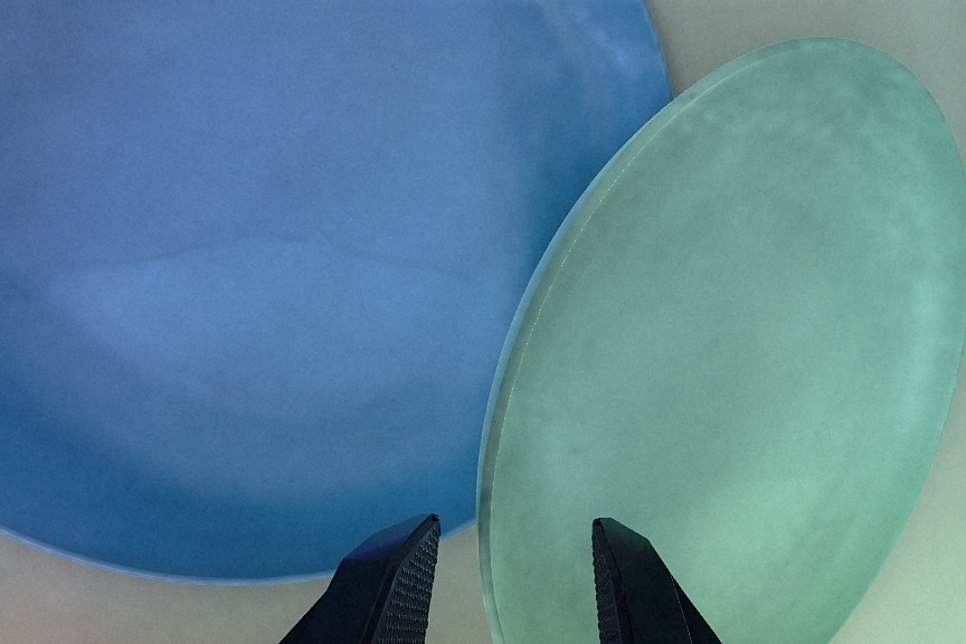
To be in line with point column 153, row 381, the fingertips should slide nine centimetres to the left.
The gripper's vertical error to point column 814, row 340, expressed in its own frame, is one centimetre up.
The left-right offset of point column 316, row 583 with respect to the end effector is six centimetres to the left.
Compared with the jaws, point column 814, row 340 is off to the right.
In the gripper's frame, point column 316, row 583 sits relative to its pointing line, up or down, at five centimetres down.
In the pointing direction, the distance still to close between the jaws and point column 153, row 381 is four centimetres.
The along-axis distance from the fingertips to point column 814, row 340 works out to nine centimetres.
